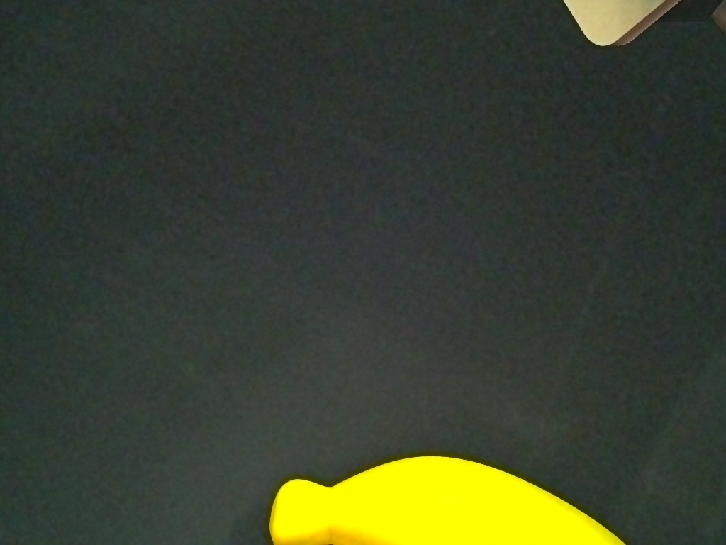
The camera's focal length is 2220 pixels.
Query: Any idea how far the spot at (x=388, y=500) is from the spot at (x=103, y=431)? (Unit: centimetres) Reply in plain English.
Result: About 7.3 centimeters apart.
Query: Any idea how far the spot at (x=296, y=524) is from the spot at (x=542, y=122)? (Unit: centimetres) Reply in plain English.
Result: About 14.7 centimeters apart.
Query: Any idea how far the spot at (x=308, y=497) is from the spot at (x=196, y=99)? (Unit: centimetres) Reply in plain English.
Result: About 13.2 centimeters apart.
Query: What distance separates the spot at (x=388, y=500) from the camera? (Unit: centimetres) Reply in plain English.
Result: 44.9 centimeters from the camera.
Query: From this vantage point, how far off is the spot at (x=308, y=497)? (Unit: centimetres) Reply in plain English.
Result: 45.7 centimeters.
Query: Give the depth of the spot at (x=103, y=431) relative to the camera. (Unit: centimetres) Reply in plain English.
Result: Looks like 48.5 centimeters.
